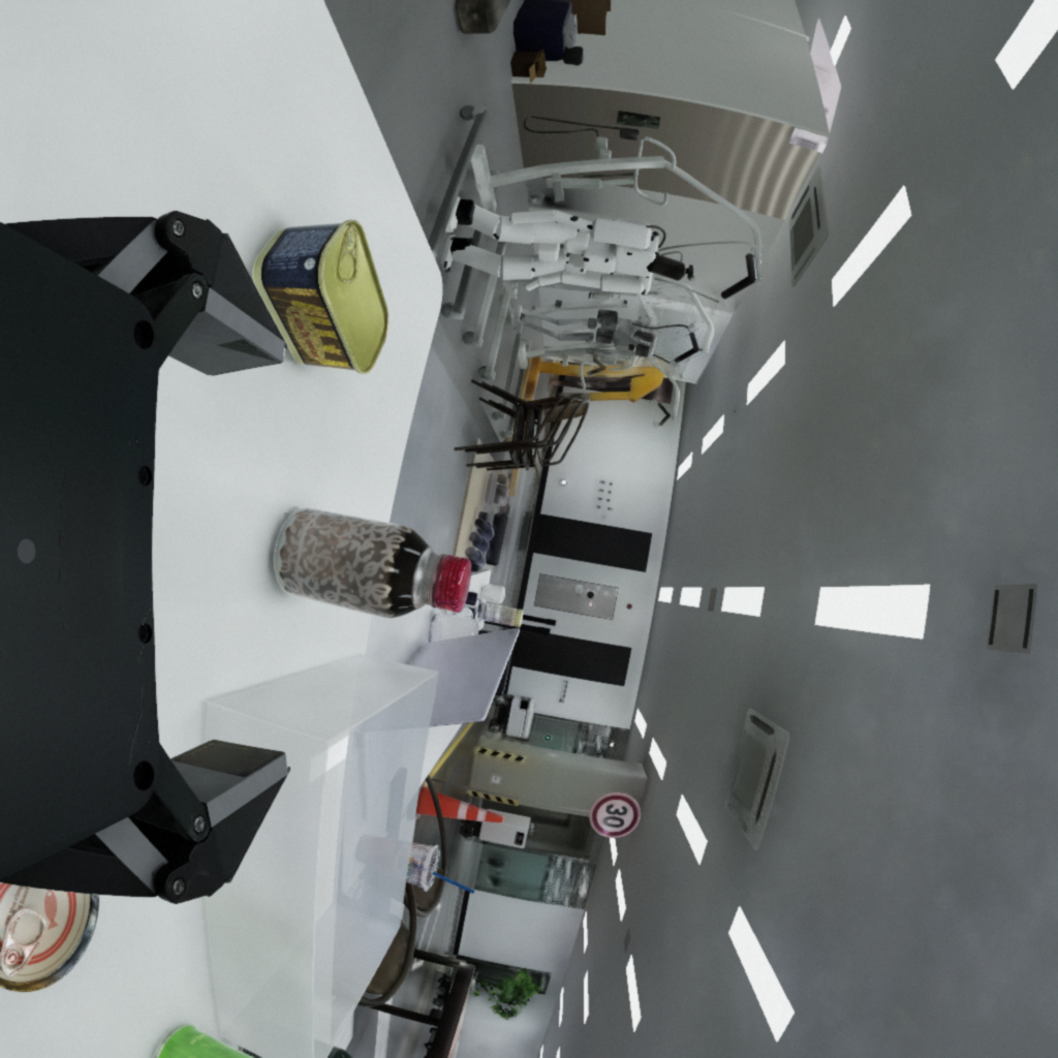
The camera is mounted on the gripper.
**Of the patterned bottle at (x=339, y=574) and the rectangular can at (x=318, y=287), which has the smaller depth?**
The rectangular can.

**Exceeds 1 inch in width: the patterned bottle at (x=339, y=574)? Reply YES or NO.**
YES.

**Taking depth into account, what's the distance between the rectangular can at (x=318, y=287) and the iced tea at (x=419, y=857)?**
38.7 inches.

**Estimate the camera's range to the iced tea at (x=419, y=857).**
34.5 inches.

